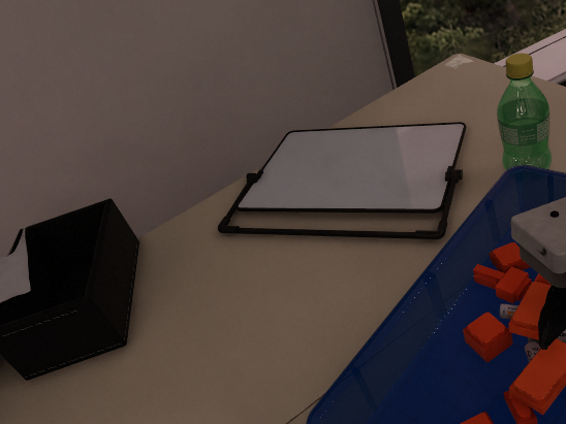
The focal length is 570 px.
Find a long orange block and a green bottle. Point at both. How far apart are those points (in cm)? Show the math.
Long orange block: pixel (545, 381), depth ≈ 46.4 cm
Green bottle: pixel (524, 127), depth ≈ 65.0 cm
Offset in the image plane ≈ 22.9 cm
Depth offset = 65.0 − 46.4 = 18.6 cm
Straight-line distance = √(offset in the image plane² + depth offset²) = √(22.9² + 18.6²) = 29.5 cm
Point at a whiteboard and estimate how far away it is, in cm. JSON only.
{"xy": [390, 153], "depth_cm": 82.4}
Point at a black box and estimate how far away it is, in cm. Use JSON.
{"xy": [62, 273], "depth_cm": 79.2}
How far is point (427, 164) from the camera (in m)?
0.78
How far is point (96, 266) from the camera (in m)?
0.65
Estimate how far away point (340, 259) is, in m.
0.69
